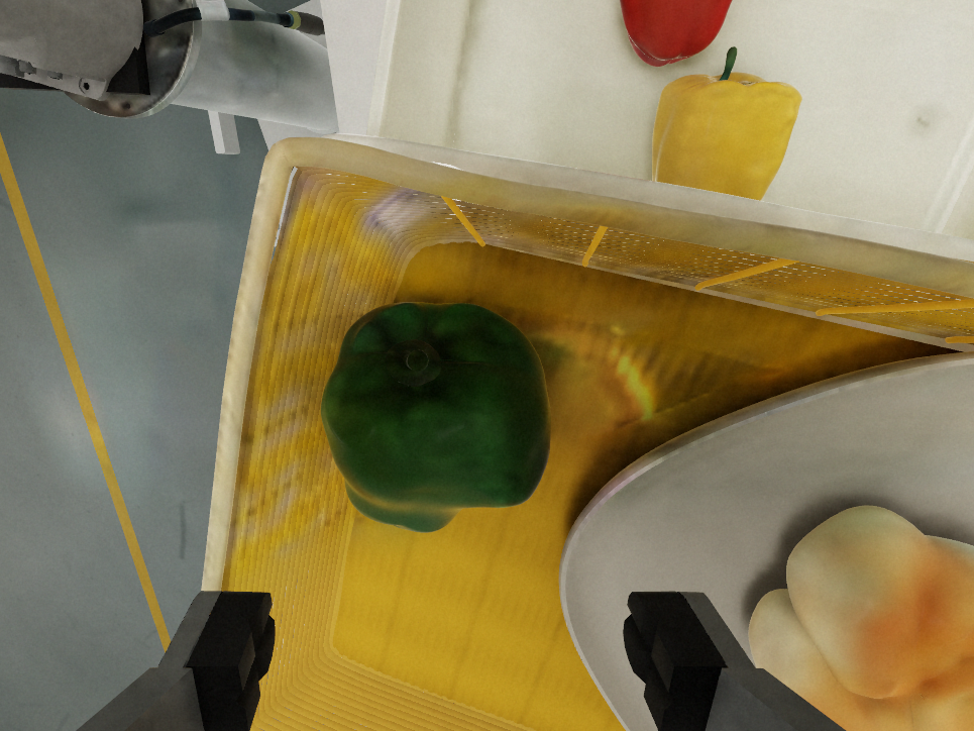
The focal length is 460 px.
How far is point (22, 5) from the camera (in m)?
0.411
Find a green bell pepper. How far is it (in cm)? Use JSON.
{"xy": [397, 428], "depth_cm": 13.4}
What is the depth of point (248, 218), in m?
1.394
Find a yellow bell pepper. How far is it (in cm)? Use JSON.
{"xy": [693, 112], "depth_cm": 25.6}
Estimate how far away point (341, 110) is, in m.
0.515
